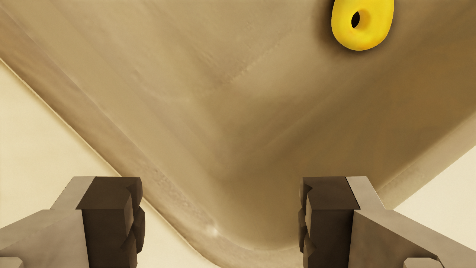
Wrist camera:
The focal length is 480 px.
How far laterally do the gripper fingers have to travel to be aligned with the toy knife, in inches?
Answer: 3in right
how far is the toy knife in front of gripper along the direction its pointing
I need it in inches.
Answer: 5in
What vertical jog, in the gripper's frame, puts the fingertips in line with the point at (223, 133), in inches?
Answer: 1in down
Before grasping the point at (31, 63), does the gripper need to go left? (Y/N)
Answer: Y
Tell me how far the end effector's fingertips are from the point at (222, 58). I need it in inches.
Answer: 5in
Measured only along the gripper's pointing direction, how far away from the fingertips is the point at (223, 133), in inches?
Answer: 5in
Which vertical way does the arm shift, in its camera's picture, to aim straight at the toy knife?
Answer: up
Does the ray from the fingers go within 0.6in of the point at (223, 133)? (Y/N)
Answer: N
